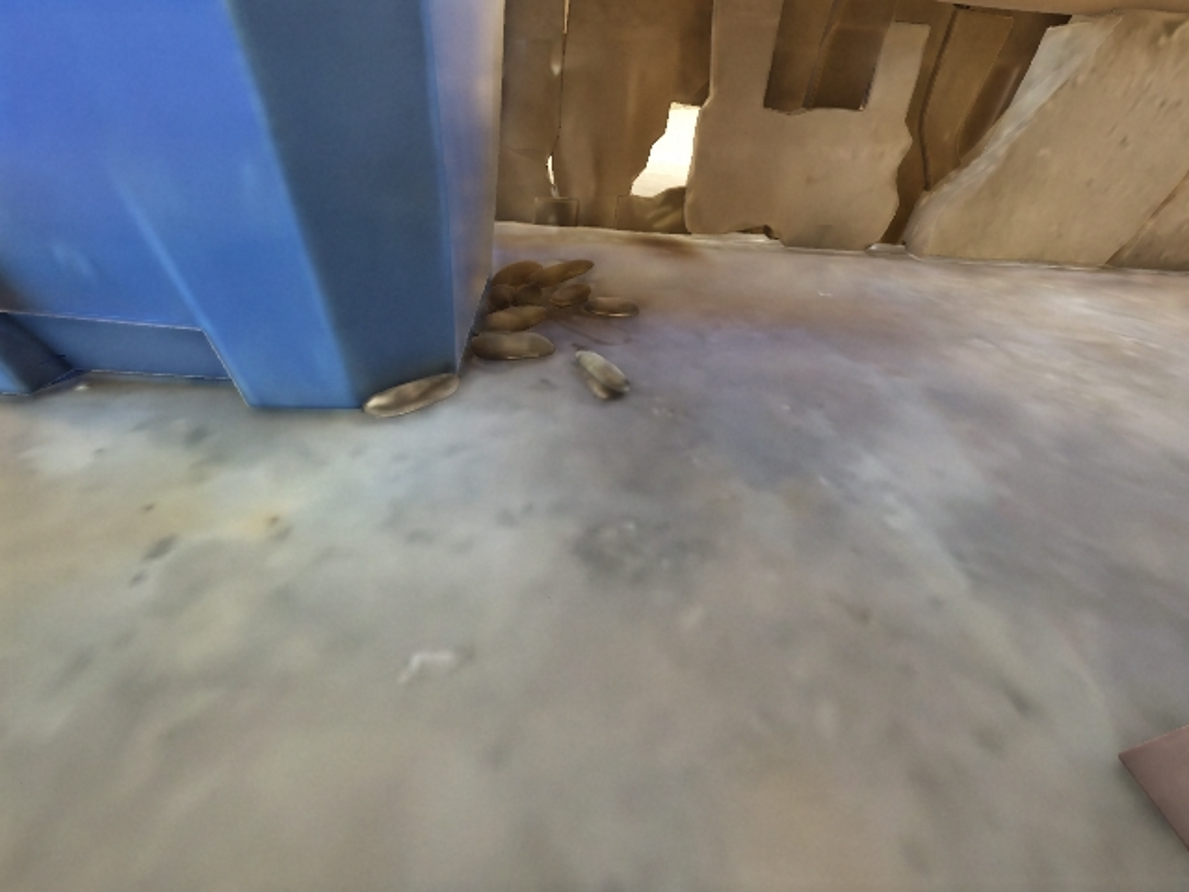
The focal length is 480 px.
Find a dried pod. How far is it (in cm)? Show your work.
Location: (498, 344)
Opposite edges: (471, 345), (553, 345)
Apparent size = 553 - 471 = 82 px
Physical size ≈ 4.6 cm
Distance from the camera = focal length · physical size / apparent size = 480 · 4.6 / 82 = 26.9 cm
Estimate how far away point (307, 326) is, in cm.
19.5
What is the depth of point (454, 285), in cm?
22.5
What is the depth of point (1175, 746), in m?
0.122
